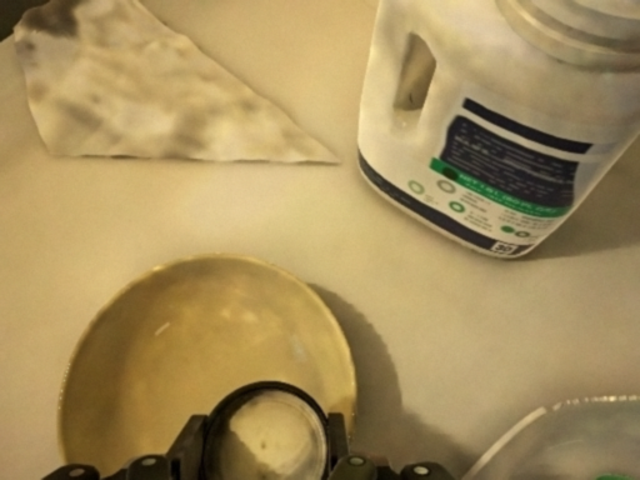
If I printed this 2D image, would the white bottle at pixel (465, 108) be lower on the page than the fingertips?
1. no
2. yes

1.

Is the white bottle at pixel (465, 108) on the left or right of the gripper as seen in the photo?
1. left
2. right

2.

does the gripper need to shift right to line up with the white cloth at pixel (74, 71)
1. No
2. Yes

1.

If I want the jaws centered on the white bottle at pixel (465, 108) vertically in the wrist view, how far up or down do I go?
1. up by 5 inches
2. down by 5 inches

1.

